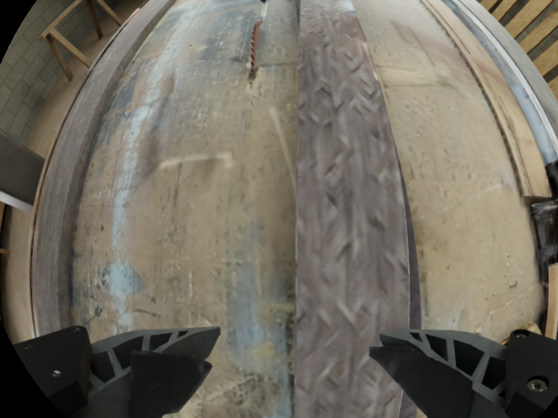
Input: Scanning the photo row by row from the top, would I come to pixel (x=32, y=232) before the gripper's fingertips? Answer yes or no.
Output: Yes.
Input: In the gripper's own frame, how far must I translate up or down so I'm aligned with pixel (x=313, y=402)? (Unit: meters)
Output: The up/down move of the end effector in its own frame that lines it up with pixel (x=313, y=402) is 0.053 meters down.
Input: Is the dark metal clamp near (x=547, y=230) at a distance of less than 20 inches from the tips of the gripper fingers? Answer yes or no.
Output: yes
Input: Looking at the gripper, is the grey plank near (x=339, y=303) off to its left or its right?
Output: Right.
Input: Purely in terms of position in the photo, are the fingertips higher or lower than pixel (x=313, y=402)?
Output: The fingertips are higher in the photo.
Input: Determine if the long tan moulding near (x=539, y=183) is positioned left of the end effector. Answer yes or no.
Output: no
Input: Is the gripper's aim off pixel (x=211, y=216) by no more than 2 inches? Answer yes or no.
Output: no
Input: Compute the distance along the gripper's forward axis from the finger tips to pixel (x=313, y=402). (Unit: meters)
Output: That'd be 0.015 meters.
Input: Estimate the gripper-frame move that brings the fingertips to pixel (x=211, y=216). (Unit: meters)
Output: The gripper should go 0.070 meters left, 0.064 meters up and 0.075 meters forward.
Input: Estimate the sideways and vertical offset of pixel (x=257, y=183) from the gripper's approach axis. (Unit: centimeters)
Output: The in-plane displacement from the gripper axis to pixel (x=257, y=183) amounts to 3.3 centimeters left and 9.3 centimeters up.
